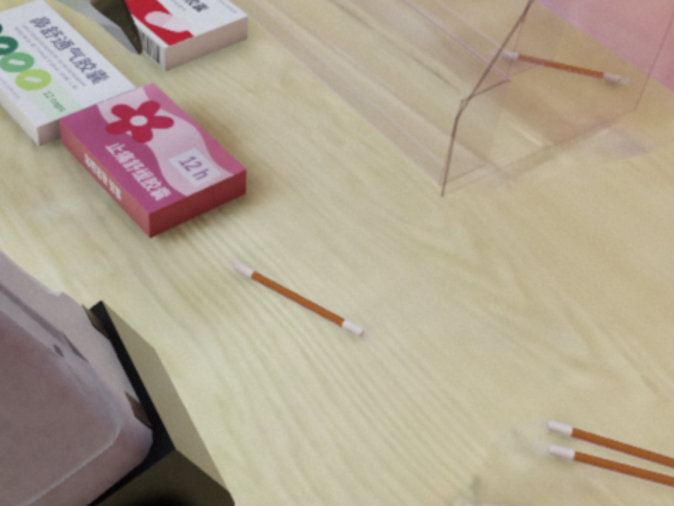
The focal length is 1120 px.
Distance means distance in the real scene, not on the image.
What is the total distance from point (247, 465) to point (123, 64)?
33.5 centimetres

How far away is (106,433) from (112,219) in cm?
34.1

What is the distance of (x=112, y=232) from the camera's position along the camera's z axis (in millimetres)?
640

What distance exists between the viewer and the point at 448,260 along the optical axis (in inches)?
25.42

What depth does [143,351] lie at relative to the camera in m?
0.382

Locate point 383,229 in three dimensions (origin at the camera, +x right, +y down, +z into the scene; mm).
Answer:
(27, -14, 660)

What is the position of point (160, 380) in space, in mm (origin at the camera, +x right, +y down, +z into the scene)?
(-60, 43, 376)

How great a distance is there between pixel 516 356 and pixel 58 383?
341 millimetres

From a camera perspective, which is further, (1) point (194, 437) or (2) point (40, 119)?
(2) point (40, 119)

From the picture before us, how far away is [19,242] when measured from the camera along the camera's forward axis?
2.063 ft

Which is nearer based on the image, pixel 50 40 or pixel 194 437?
pixel 194 437

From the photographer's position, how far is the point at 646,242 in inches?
26.35

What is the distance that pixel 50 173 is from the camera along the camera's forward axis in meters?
0.672

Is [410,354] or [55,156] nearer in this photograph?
[410,354]

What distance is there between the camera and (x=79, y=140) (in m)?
0.665

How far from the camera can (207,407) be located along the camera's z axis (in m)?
0.559

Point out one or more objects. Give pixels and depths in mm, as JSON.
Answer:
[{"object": "cotton swab", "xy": [315, 307], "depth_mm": 605}]

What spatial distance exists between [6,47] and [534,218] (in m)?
0.364
